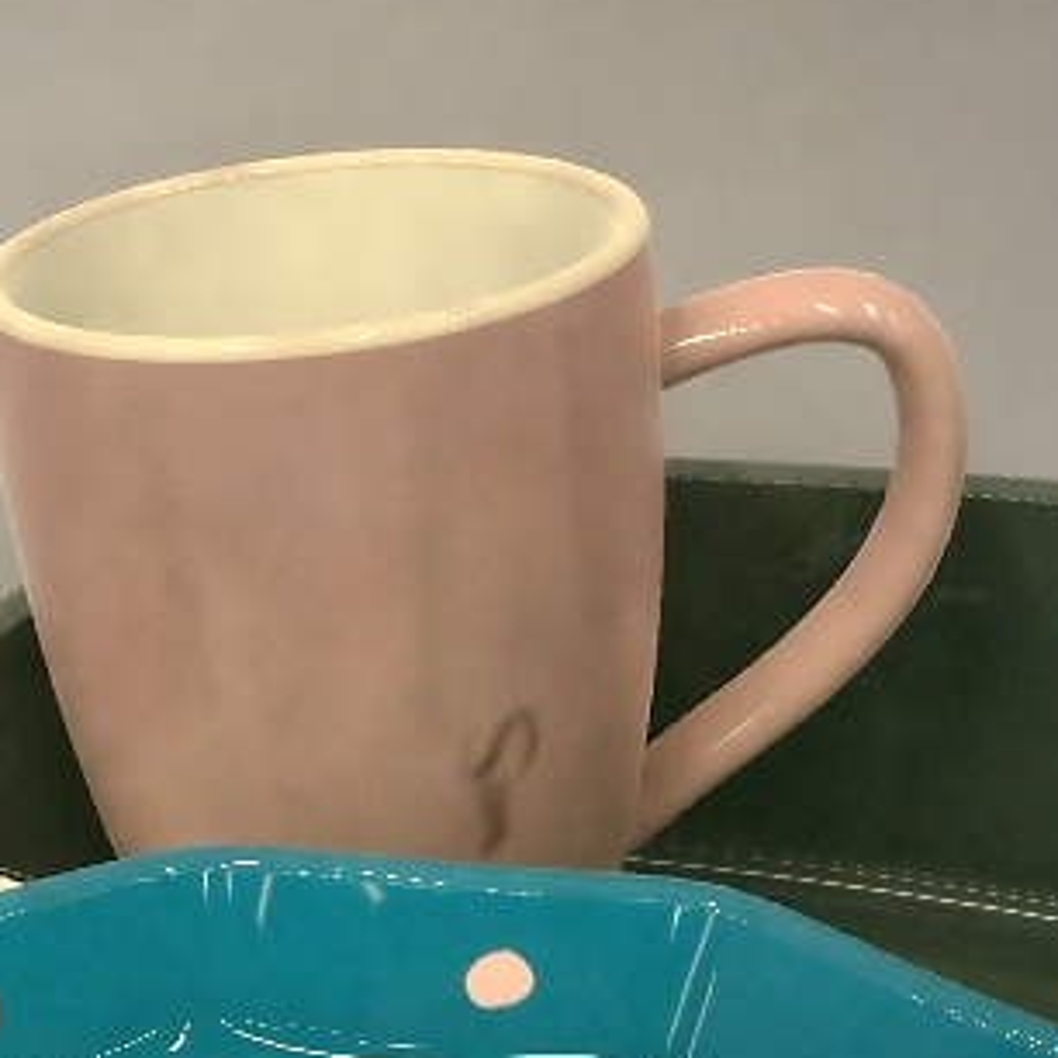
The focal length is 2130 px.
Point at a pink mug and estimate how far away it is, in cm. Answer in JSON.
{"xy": [461, 589], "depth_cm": 23.7}
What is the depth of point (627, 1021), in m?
0.199
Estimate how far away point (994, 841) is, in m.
0.307
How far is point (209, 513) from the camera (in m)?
0.233
